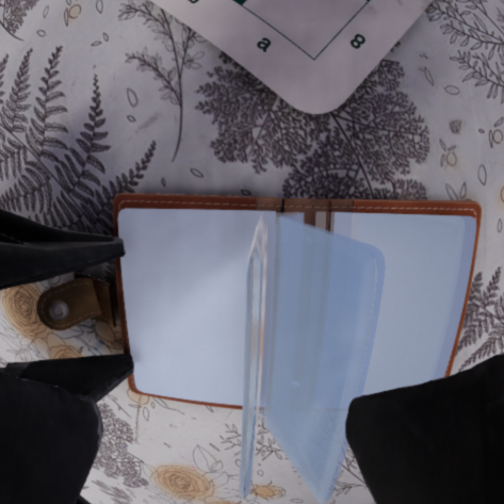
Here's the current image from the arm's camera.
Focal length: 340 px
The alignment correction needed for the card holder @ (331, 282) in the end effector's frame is 1.1 in right and 1.0 in up.
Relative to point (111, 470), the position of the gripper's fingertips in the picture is higher.
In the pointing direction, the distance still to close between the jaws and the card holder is 0.5 in.
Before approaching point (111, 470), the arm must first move 3.0 in left and 5.7 in down.
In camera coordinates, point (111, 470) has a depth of 7.2 in.
